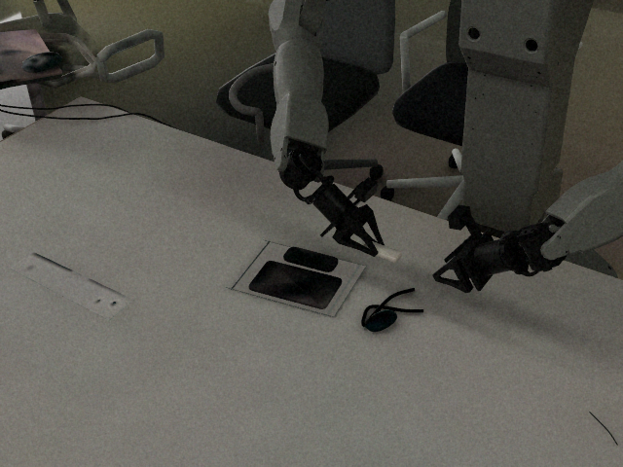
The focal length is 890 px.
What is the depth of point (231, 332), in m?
1.710
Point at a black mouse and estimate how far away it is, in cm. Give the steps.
Position in the image: (55, 58)
Edge pixels: (22, 68), (61, 55)
Apparent span = sqrt((61 - 22)^2 + (68 - 55)^2) = 41 px
True span: about 10.5 cm
Distance from the camera = focal length * true span / apparent span = 890 * 10.5 / 41 = 227.9 cm
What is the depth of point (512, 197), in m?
2.013
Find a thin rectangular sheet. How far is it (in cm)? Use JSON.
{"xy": [257, 260], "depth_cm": 188.3}
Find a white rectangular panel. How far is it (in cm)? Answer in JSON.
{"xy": [45, 269], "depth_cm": 188.2}
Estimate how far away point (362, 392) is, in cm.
157.2
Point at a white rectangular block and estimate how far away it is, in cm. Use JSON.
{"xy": [390, 257], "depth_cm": 167.9}
